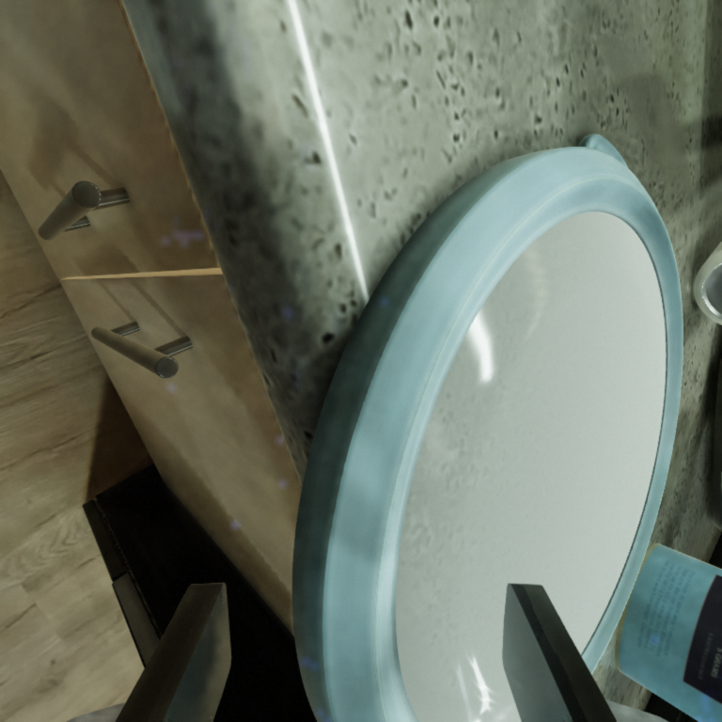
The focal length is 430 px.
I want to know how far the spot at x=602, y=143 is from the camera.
149 millimetres
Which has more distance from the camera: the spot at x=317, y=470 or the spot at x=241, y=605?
The spot at x=241, y=605
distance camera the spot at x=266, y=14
74 millimetres
